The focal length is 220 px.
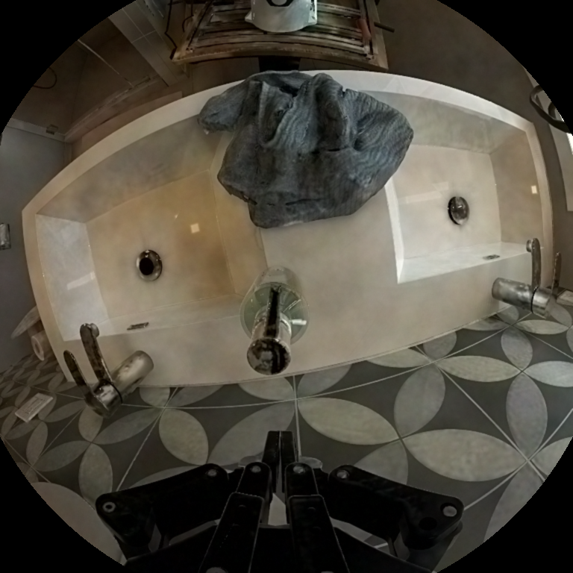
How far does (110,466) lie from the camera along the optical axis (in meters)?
0.161

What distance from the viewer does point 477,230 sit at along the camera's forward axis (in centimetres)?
42.7

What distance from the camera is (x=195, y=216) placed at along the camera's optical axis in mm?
415

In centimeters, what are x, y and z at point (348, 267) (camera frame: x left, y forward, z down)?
(-9.2, 31.8, -2.8)

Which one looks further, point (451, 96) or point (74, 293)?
point (74, 293)

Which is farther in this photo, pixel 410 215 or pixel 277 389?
pixel 410 215

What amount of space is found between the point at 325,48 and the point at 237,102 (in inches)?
15.82

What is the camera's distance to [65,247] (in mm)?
357

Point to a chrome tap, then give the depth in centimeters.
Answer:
[136,365], 30.8 centimeters

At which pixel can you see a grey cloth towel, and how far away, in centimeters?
(304, 118), 20.7 centimeters

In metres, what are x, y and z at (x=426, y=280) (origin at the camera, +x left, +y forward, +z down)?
(-0.236, 0.325, -0.009)

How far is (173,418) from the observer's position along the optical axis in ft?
0.897

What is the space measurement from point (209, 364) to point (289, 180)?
0.313m

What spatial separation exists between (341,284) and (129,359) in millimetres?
379

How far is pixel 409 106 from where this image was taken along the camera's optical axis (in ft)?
0.899

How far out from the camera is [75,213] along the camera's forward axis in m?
0.353

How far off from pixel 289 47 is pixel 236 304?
0.666 metres

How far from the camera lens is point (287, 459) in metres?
0.083

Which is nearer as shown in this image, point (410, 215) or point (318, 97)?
point (318, 97)
